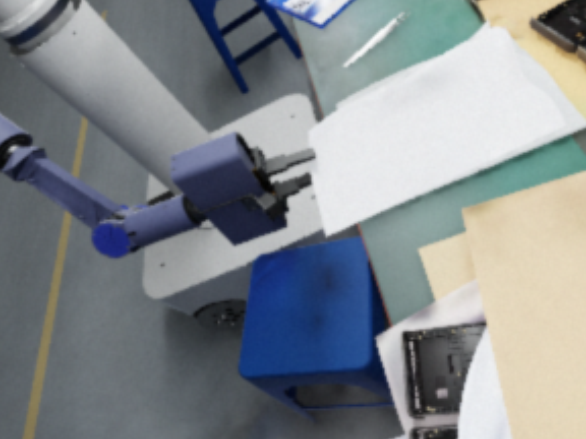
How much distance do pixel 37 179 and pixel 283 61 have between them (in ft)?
5.26

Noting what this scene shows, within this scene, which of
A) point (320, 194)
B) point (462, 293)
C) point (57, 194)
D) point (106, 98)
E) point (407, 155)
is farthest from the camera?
point (106, 98)

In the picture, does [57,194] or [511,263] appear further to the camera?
[57,194]

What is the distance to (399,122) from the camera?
1.544 feet

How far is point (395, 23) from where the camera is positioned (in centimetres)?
62.0

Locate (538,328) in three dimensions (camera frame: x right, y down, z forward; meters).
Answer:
(0.184, 0.080, 0.246)

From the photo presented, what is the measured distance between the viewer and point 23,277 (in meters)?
2.02

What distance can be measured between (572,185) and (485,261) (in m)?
0.10

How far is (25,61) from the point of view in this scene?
2.601 feet

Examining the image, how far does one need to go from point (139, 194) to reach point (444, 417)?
73.22 inches

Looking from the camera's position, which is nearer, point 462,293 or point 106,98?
point 462,293

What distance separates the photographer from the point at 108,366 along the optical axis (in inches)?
57.06

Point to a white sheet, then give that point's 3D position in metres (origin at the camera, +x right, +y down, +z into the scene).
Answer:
(381, 133), at (0.120, -0.103, 0.477)

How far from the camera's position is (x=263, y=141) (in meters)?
1.20

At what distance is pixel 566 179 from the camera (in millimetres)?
296

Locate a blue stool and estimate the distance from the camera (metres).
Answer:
(285,338), 0.708 metres

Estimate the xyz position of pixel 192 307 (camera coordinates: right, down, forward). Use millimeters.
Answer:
(-252, 256, 1103)

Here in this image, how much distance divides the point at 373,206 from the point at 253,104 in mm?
1600

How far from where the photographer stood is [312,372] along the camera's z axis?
2.119 ft
